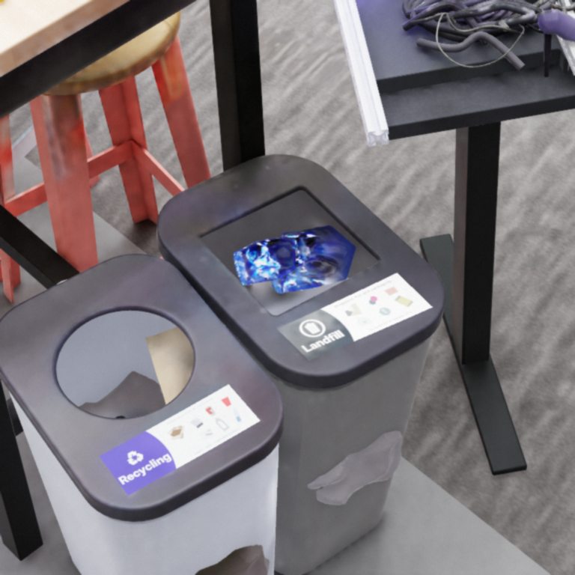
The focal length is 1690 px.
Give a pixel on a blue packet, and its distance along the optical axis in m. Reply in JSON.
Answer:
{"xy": [302, 250], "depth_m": 2.547}

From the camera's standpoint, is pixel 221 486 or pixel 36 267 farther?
pixel 36 267

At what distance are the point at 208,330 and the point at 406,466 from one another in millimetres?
639

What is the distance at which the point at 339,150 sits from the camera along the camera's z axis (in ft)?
11.022

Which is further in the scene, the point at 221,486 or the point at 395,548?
the point at 395,548

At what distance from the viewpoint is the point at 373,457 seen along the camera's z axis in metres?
2.536

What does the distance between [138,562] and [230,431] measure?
0.742 ft

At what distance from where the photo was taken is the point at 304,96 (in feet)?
11.378

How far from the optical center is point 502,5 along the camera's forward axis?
214.1cm

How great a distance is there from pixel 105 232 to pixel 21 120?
1.235ft

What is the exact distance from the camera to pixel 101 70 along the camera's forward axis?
2.499 meters

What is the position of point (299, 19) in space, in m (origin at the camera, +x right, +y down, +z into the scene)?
(0.026, -0.573, 3.628)

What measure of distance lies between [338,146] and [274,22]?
1.342 ft

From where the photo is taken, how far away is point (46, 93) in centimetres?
250.2

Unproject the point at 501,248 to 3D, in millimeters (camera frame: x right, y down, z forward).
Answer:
(400, -73, 3169)

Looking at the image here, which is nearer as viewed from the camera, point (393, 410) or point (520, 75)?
point (520, 75)

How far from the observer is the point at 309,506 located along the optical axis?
100.69 inches

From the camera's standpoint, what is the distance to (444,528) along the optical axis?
9.071 feet
